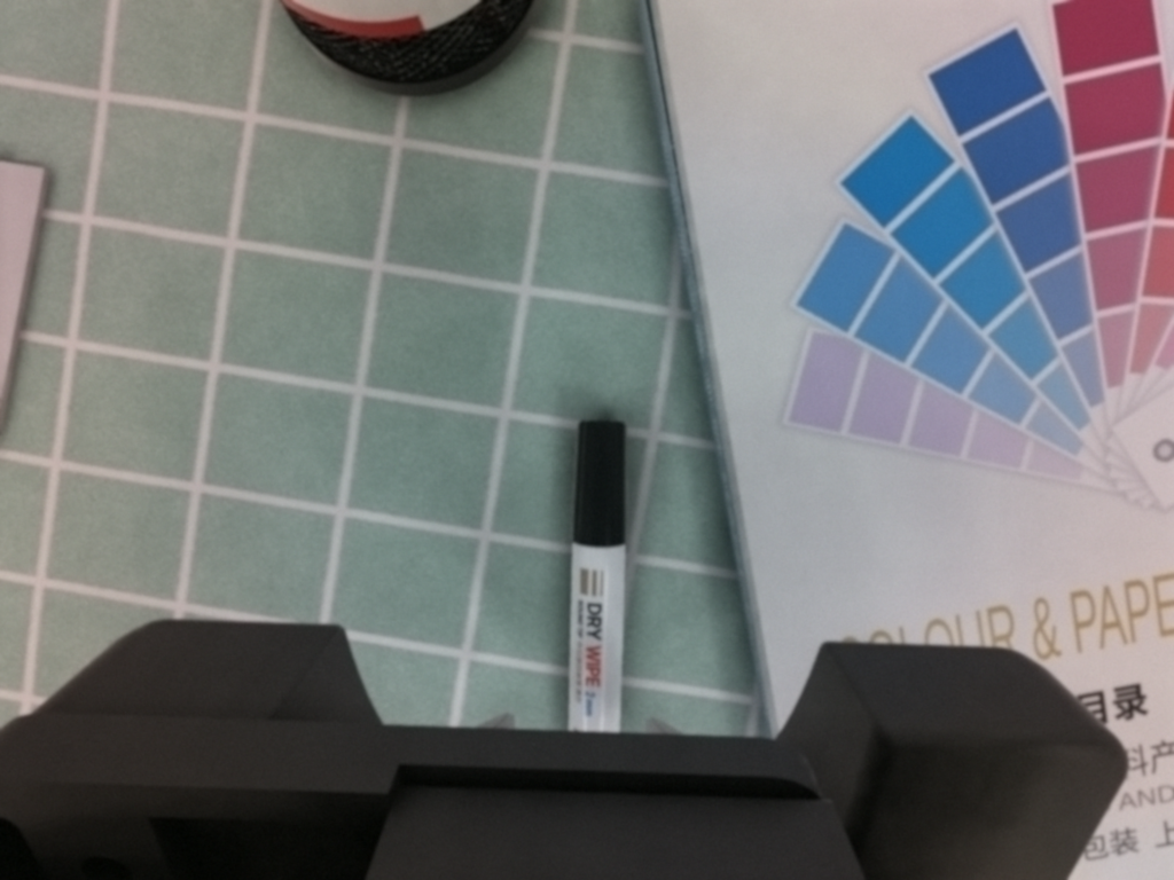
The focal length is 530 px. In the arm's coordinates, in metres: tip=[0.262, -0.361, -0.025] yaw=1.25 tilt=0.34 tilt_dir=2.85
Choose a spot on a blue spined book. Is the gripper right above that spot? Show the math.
Blue spined book: pixel (649, 23)
Where the gripper would land: (581, 711)
Error right in the picture ≈ 0.014 m
Error up in the picture ≈ 0.200 m
Picture right, in the arm's axes = (cos(yaw), sin(yaw)) = (cos(1.25), sin(1.25)) = (0.315, 0.949)
Picture up, in the arm's axes = (-sin(yaw), cos(yaw)) = (-0.949, 0.315)
Move = error right × picture right + error up × picture up = 0.014 × (0.315, 0.949) + 0.200 × (-0.949, 0.315) = (-0.185, 0.076) m
Goal = tip + move = (0.262, -0.361) + (-0.185, 0.076) = (0.077, -0.285) m
Distance to move = √((-0.185)² + 0.076²) = 0.200 m
Lined up (within 0.02 m)? 0.200 ≥ 0.02, so no
